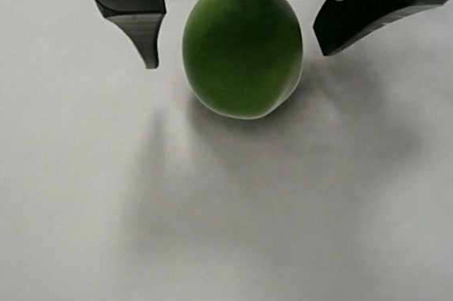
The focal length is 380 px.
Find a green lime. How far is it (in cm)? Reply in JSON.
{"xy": [262, 61], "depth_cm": 17.7}
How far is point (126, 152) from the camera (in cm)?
22.4
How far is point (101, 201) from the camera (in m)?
0.212
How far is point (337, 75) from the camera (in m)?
0.235
